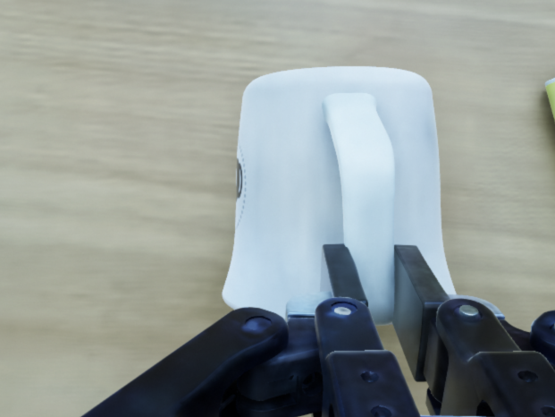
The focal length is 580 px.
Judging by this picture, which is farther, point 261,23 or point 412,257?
point 261,23

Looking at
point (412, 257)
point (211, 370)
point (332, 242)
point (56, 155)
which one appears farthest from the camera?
point (56, 155)

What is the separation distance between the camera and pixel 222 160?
295 millimetres

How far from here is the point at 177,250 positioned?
0.959 ft

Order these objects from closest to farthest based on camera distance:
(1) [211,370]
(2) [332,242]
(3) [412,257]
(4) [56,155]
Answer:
(1) [211,370] < (3) [412,257] < (2) [332,242] < (4) [56,155]

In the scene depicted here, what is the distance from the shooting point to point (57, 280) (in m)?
0.292

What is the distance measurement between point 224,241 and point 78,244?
0.243 ft

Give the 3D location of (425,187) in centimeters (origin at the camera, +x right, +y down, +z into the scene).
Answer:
(5.4, -0.8, 21.1)

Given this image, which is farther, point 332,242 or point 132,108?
point 132,108

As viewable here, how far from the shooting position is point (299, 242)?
0.665ft

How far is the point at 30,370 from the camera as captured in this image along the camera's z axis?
29.0 centimetres

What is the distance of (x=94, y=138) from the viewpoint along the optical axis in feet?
0.970

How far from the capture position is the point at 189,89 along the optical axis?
0.297m

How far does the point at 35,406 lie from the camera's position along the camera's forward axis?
0.948 feet

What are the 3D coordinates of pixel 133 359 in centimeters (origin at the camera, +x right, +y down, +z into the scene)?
(-7.2, 7.5, 29.0)

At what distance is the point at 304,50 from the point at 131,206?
118 millimetres

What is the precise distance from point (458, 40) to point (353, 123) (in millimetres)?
150

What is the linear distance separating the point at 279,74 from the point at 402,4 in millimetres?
122

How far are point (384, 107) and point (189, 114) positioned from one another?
0.414ft

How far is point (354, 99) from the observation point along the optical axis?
194 mm

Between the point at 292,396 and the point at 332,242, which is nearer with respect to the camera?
the point at 292,396

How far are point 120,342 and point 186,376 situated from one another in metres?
0.203

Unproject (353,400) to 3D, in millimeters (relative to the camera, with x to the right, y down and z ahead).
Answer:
(12, 29, 89)
